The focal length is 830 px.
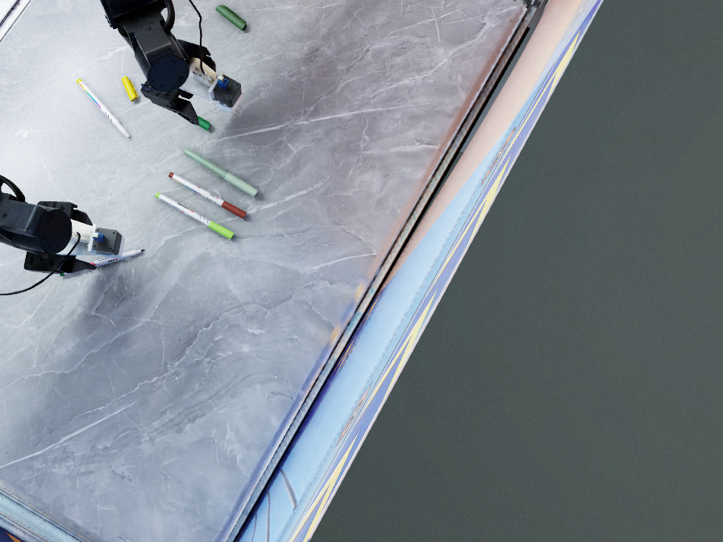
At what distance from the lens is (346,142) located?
1.38 m

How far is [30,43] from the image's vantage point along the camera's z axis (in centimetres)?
135.5

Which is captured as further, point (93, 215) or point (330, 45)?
point (330, 45)

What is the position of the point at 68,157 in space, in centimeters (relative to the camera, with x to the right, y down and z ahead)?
(-47.4, -18.3, 132.1)

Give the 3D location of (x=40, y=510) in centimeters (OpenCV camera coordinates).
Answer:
(-49.4, 36.9, 125.4)

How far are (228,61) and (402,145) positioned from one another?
32.4 centimetres

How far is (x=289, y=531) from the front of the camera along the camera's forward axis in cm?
48.2

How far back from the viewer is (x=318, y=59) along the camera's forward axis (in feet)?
4.60

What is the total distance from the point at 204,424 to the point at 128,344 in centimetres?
17.2

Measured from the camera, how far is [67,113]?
133.6cm

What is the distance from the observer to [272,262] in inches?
52.04

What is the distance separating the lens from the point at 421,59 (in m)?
1.42

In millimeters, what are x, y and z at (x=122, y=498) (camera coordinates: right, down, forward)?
(-359, 342, 1226)

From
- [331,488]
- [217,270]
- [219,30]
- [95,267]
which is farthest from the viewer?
[219,30]

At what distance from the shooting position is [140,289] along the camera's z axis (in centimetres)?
129.0

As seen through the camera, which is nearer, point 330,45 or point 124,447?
point 124,447

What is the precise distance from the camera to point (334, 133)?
1.38m

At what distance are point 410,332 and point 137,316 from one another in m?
0.92

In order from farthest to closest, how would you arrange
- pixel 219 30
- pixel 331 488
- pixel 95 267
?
pixel 219 30, pixel 95 267, pixel 331 488

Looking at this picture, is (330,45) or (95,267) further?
(330,45)

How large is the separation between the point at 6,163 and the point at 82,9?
0.965ft

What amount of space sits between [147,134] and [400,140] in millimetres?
419

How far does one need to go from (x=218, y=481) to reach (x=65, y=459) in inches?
9.13
